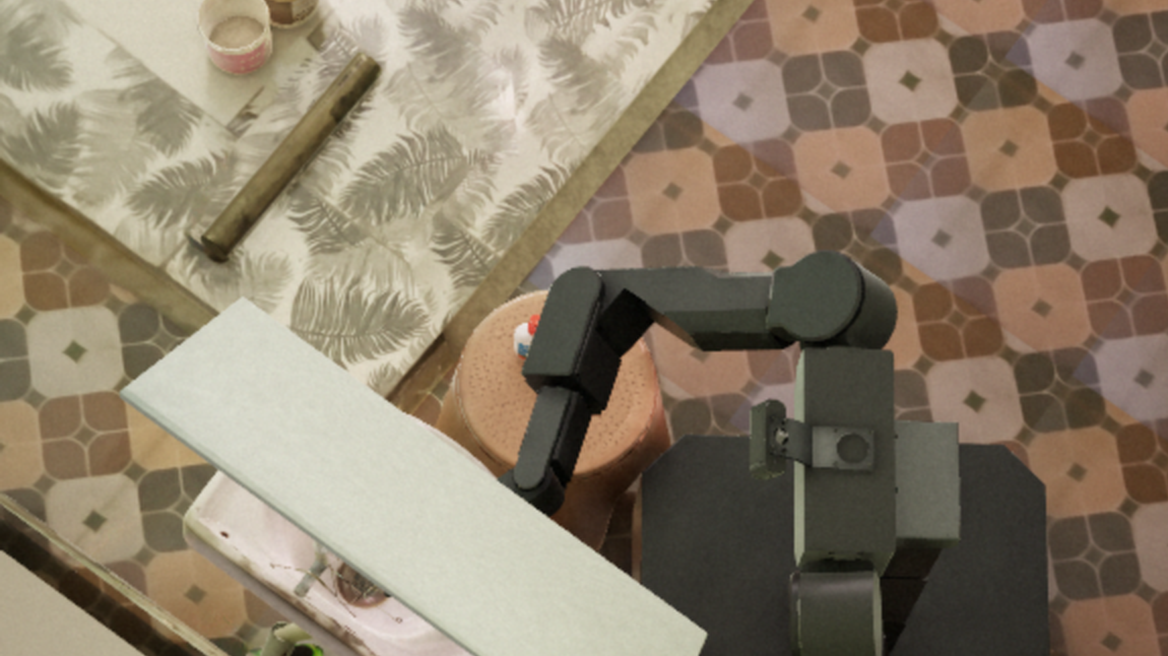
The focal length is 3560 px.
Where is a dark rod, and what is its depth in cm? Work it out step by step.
Pixel: (326, 104)
Edges: (211, 249), (372, 59)
Size in pixels = √((372 - 211)² + (249 - 59)²) = 249 px
Actual size ≈ 40.7 cm
Depth = focal length × actual size / size in pixels = 3560 × 40.7 / 249 = 581.9 cm
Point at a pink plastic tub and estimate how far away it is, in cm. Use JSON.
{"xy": [244, 19], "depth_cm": 572.7}
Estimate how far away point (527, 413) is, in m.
5.200
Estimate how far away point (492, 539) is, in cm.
409.7
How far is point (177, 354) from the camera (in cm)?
413.1
